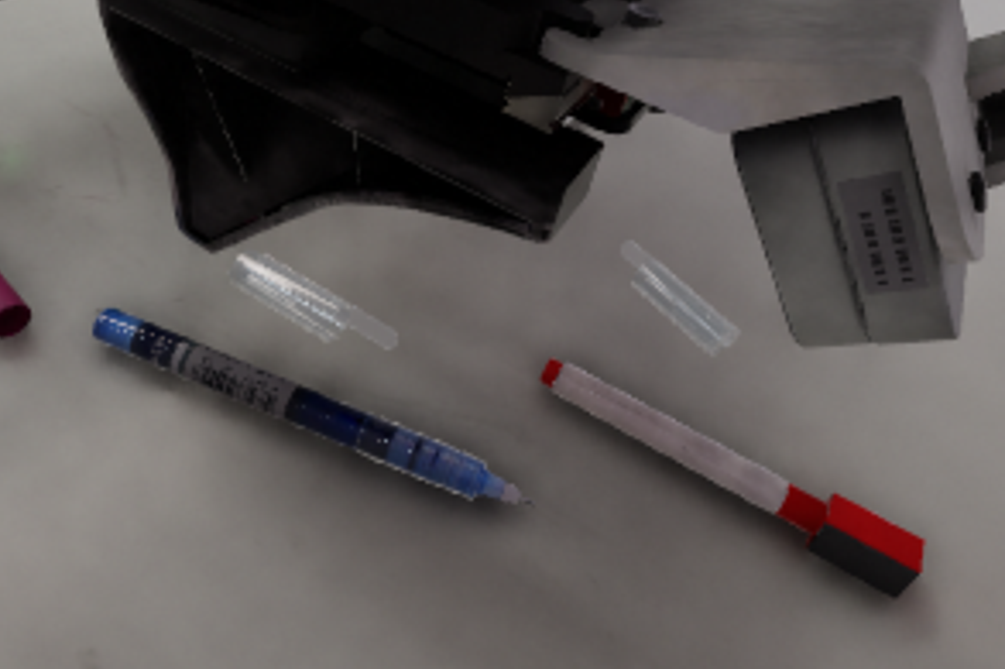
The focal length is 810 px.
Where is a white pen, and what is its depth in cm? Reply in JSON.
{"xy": [756, 478], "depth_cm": 21.6}
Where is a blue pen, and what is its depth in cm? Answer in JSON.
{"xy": [200, 368], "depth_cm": 21.2}
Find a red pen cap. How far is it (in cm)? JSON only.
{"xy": [876, 560], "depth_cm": 20.3}
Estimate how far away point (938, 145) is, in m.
0.101
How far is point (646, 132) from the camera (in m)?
0.369
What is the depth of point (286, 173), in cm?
18.4
